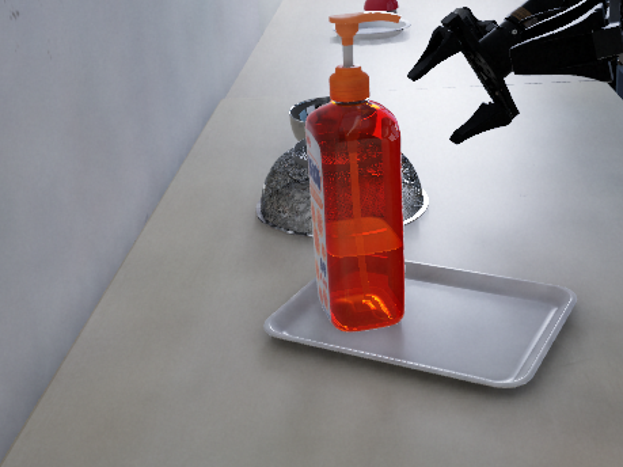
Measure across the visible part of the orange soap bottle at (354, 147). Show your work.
Real span ≈ 28.6 cm
Edge pixels: (352, 13), (357, 331)
Span in the image = √((357 - 352)² + (331 - 13)²) = 318 px
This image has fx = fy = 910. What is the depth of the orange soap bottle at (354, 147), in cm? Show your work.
Depth = focal length × real span / span in the image = 910 × 28.6 / 318 = 81.8 cm
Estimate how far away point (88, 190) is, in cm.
94.5
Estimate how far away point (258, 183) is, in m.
1.258
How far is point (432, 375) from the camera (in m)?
0.782
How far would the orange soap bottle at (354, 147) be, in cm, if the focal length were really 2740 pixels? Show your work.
Depth = focal length × real span / span in the image = 2740 × 28.6 / 318 = 246.4 cm
